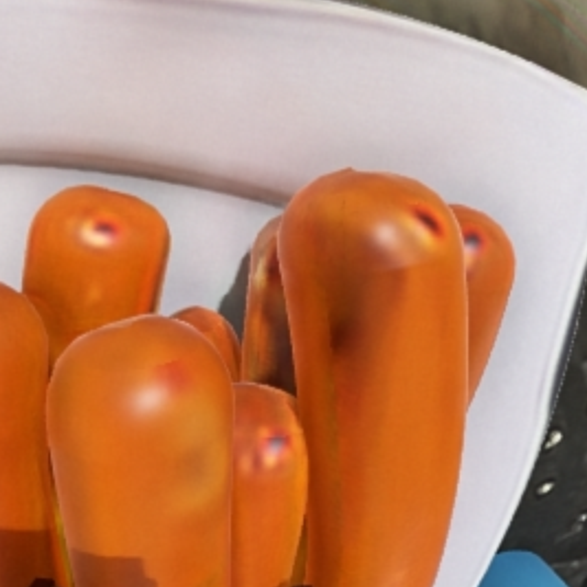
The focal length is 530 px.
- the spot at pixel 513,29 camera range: 10.4cm
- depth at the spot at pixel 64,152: 9.4cm
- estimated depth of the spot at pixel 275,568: 8.2cm
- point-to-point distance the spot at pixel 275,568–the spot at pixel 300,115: 8.0cm
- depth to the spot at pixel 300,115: 9.1cm
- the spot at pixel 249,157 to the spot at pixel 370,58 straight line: 2.9cm
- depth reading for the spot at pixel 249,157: 9.6cm
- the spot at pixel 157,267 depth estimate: 8.9cm
